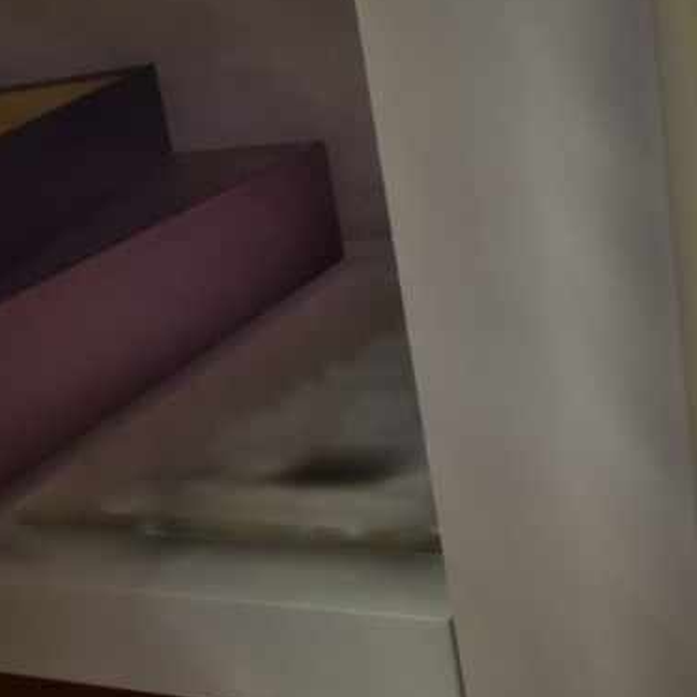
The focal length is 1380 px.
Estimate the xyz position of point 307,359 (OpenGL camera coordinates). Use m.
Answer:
(-0.014, -0.004, -0.460)

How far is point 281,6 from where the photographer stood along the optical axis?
61.0cm

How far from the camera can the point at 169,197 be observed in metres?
0.520

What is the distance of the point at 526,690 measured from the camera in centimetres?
28.8

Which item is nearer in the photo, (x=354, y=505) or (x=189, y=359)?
(x=354, y=505)

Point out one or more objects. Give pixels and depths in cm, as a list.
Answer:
- box [66,292]: 43.3 cm

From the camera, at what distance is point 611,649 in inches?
10.83

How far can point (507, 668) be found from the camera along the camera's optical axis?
0.945ft

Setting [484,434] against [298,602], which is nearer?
[484,434]

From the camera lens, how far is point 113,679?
1.137 ft

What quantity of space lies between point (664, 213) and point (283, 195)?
0.327 metres

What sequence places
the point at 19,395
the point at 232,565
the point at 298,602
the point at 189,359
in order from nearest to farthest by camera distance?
the point at 298,602
the point at 232,565
the point at 19,395
the point at 189,359

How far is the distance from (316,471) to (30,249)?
158mm

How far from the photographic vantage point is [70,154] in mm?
514

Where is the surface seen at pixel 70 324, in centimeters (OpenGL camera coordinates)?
(-8.8, 0.8, -43.4)

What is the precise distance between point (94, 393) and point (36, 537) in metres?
0.081

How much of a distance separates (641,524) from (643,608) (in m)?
0.019

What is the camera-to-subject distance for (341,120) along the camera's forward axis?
617 millimetres
